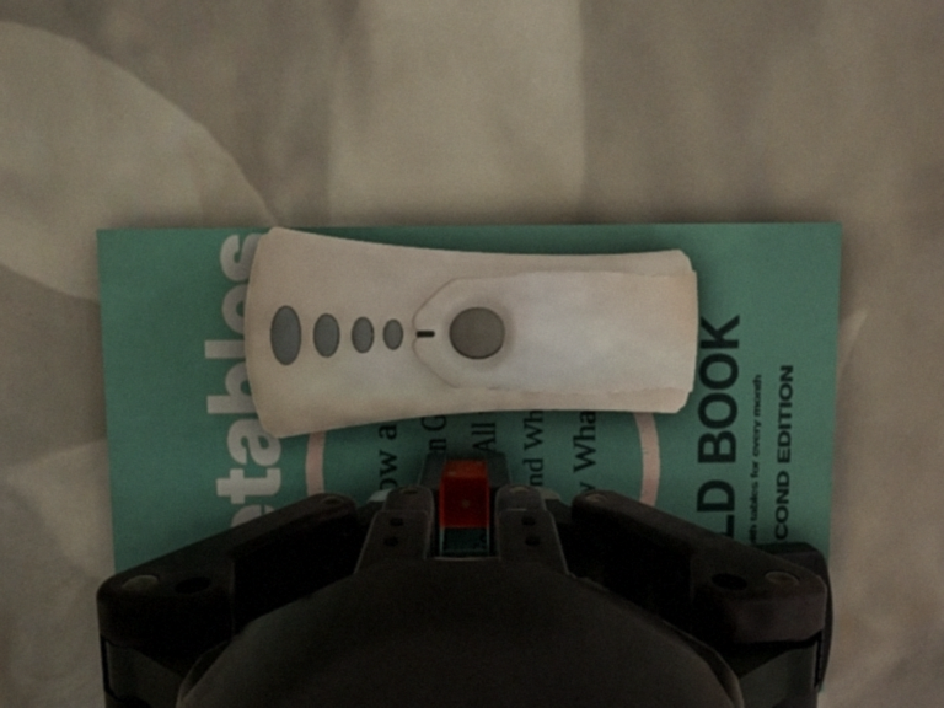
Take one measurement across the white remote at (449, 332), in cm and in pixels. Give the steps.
Physical size ≈ 12.8 cm
Edge pixels: (244, 332), (696, 332)
Apparent size = 696 − 244 = 452 px
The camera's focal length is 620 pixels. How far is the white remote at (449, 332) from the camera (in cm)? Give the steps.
Depth = focal length × physical size ÷ apparent size = 620 × 12.8 ÷ 452 = 17.6 cm
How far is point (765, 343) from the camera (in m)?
0.202
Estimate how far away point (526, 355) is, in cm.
16.9
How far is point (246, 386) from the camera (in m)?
0.201
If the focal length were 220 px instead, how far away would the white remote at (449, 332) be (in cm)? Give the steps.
Depth = focal length × physical size ÷ apparent size = 220 × 12.8 ÷ 452 = 6.2 cm
